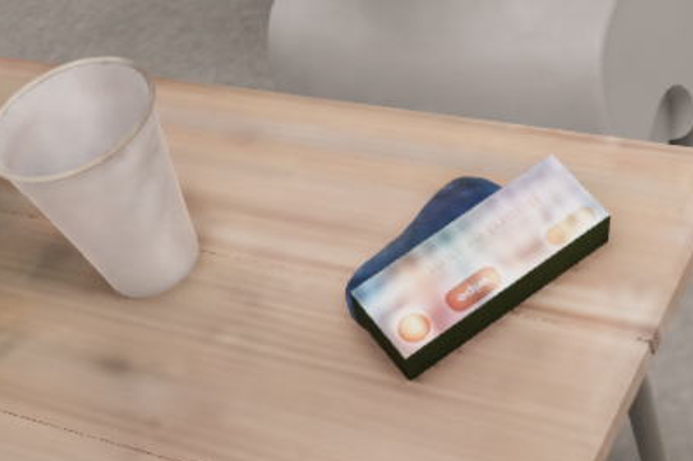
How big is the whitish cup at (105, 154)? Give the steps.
True span ≈ 14.3 cm
Endpoints: (30, 81), (198, 244)
Apparent span = √((198 − 30)² + (244 − 81)²) = 234 px
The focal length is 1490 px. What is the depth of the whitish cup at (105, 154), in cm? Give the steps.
Depth = focal length × true span / apparent span = 1490 × 14.3 / 234 = 91.1 cm
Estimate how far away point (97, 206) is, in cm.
86.5
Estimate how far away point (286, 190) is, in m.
0.974
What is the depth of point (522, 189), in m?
0.852
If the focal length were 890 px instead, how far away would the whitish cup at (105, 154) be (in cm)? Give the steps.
Depth = focal length × true span / apparent span = 890 × 14.3 / 234 = 54.4 cm
